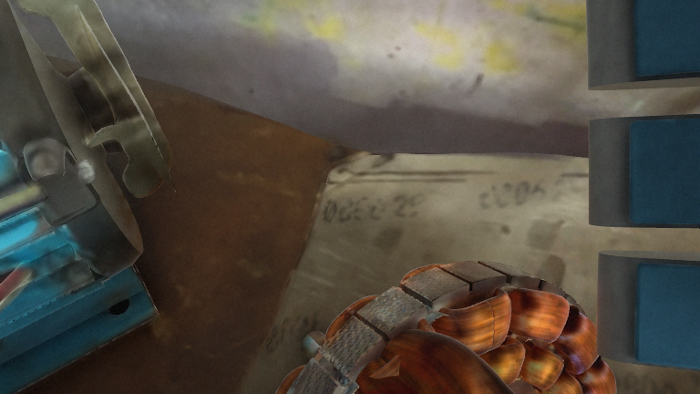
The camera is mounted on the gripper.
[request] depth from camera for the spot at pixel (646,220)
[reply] 0.121m
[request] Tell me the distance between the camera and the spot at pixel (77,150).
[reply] 0.185m
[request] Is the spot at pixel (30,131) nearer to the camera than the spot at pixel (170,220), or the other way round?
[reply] the spot at pixel (30,131)
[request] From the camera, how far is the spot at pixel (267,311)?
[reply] 0.266m
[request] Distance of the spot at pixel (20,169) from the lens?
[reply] 0.161m
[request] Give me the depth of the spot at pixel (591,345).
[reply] 0.175m
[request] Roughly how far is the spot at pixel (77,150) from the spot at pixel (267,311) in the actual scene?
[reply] 0.118m
